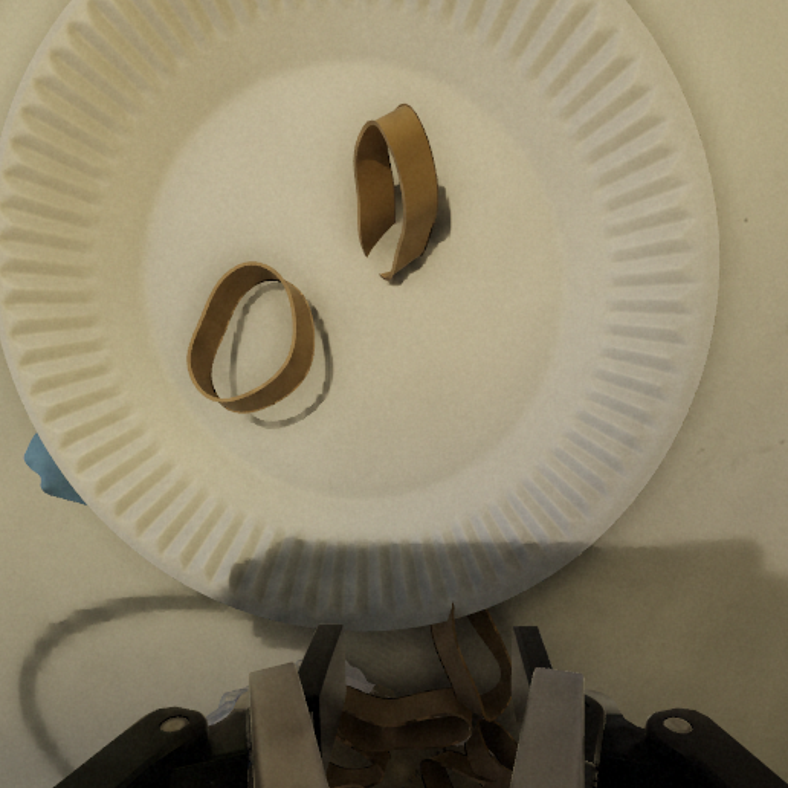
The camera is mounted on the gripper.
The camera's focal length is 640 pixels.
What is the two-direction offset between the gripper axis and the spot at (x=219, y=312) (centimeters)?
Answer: Go 6.6 cm left and 9.3 cm up.
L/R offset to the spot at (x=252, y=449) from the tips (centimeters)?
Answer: Best guess: 6.2 cm left.
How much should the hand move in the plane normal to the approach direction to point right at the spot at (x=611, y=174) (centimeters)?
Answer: Go 5.6 cm right and 13.4 cm up.
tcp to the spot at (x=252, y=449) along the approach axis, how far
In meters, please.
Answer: Looks like 0.059 m.
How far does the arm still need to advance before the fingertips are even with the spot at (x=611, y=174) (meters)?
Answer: Approximately 0.048 m.
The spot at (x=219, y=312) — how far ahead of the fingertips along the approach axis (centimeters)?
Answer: Looks like 4.5 cm.
